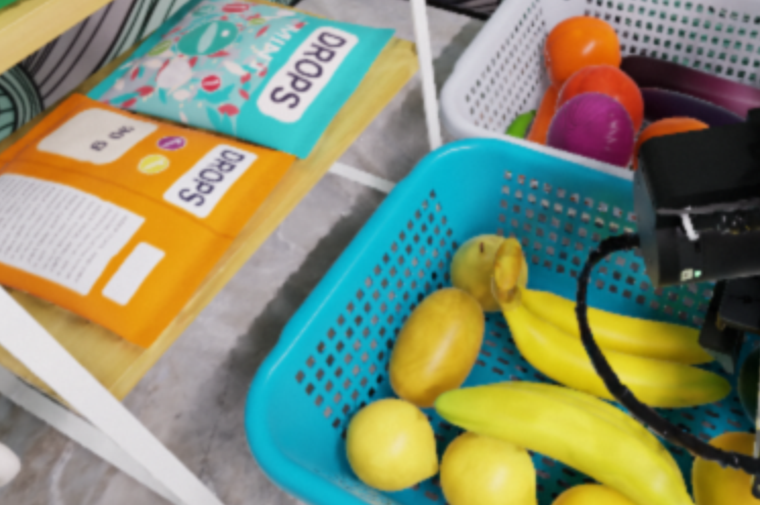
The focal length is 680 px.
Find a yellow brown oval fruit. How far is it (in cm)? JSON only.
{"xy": [441, 318], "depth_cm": 45.1}
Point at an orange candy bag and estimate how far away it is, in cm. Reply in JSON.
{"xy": [127, 251], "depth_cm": 34.0}
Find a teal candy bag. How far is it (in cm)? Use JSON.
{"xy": [212, 86], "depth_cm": 41.8}
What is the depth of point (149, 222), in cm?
35.0
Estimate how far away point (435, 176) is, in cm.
48.8
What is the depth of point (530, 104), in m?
0.662
